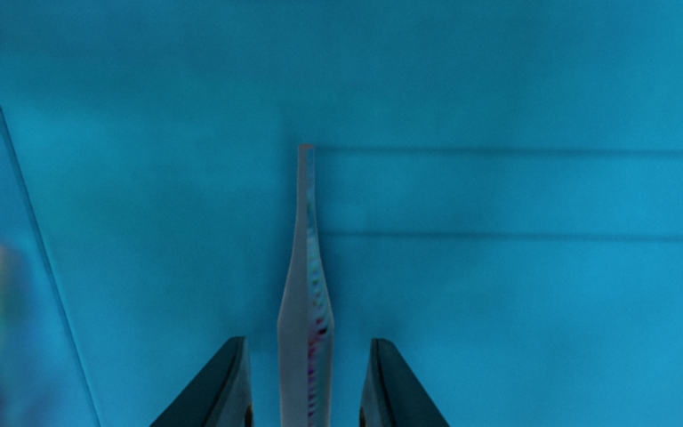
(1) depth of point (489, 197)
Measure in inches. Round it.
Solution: 3 in
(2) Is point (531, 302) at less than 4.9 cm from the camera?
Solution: No
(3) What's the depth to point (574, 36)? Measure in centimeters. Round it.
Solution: 7 cm
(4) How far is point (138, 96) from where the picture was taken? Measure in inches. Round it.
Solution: 3 in
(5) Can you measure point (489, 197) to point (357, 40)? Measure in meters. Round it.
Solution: 0.04 m
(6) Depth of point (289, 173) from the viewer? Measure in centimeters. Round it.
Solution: 8 cm
